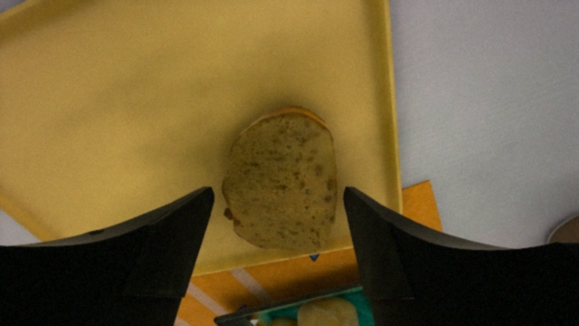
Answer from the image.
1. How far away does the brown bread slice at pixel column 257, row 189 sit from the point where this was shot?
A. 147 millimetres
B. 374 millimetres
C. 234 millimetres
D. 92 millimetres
A
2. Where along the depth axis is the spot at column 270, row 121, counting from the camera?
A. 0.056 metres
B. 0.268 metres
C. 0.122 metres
C
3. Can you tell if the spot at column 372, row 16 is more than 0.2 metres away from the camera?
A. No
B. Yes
A
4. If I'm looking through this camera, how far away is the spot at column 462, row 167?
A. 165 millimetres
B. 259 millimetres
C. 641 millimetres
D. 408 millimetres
A
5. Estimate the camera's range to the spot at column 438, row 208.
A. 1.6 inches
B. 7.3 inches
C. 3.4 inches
B
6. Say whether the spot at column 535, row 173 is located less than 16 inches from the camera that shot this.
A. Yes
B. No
A
